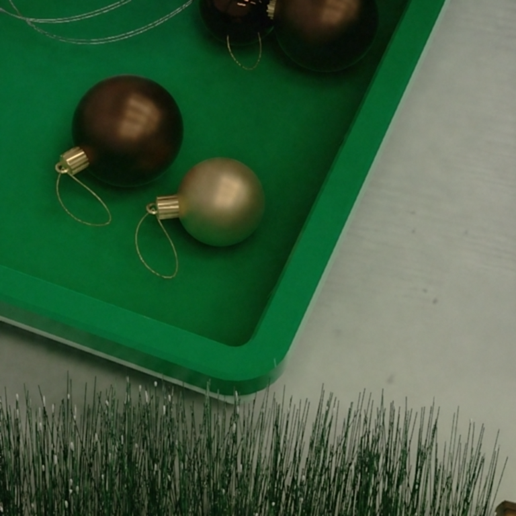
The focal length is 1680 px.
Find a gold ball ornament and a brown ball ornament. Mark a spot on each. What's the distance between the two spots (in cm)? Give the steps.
Gold ball ornament: pixel (236, 207), depth ≈ 57.3 cm
Brown ball ornament: pixel (120, 122), depth ≈ 57.7 cm
Gap across the image ≈ 5.0 cm
Depth gap = 57.7 - 57.3 = 0.4 cm
Distance = sqrt(gap across the image^2 + depth gap^2) = sqrt(5.0^2 + 0.4^2) = 5.0 cm
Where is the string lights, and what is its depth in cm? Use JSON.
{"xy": [5, 11], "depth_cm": 60.7}
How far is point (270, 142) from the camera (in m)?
0.623
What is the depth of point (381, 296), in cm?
59.8
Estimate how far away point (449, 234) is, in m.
0.616
